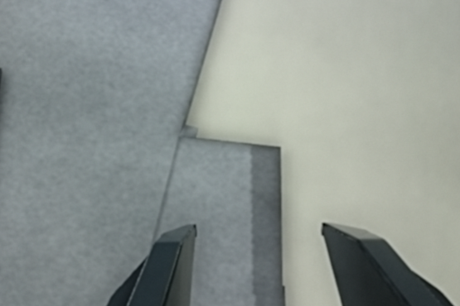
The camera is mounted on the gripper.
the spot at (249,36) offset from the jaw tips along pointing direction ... 80 millimetres
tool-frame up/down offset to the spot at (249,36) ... 63 millimetres up
